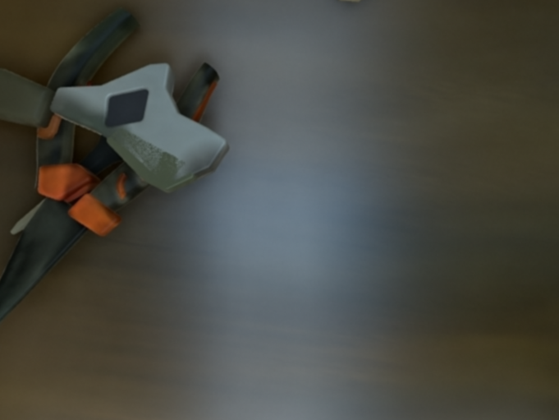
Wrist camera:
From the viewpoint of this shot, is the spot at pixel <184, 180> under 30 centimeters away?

yes

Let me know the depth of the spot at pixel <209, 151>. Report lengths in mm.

215 millimeters

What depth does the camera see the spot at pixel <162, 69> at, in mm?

219 millimeters

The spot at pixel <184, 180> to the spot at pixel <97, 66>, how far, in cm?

8.5 centimeters

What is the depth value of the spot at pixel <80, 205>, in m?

0.227 meters

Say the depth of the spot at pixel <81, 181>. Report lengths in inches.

9.0 inches

